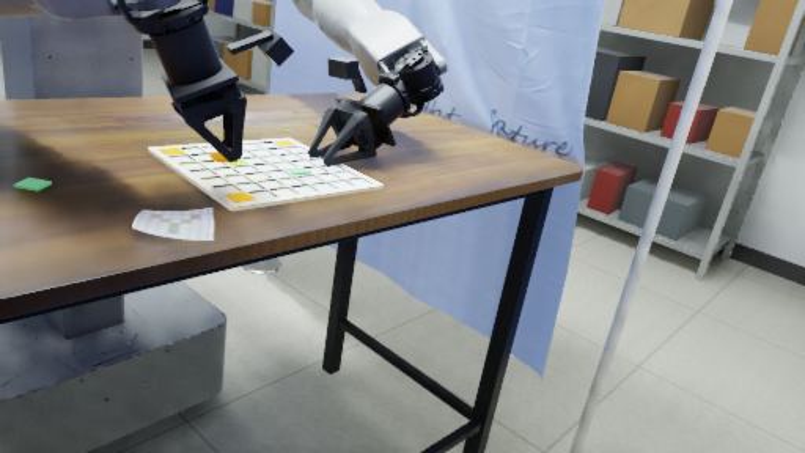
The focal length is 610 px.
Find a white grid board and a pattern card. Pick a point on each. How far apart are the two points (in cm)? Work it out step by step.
White grid board: pixel (272, 187), depth ≈ 74.8 cm
Pattern card: pixel (169, 225), depth ≈ 61.5 cm
Gap in the image plane ≈ 8.9 cm
Depth gap = 74.8 − 61.5 = 13.3 cm
Total distance = √(gap in the image plane² + depth gap²) = √(8.9² + 13.3²) = 16.0 cm
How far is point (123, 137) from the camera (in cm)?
85.6
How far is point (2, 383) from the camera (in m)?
1.09
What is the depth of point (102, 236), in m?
0.57
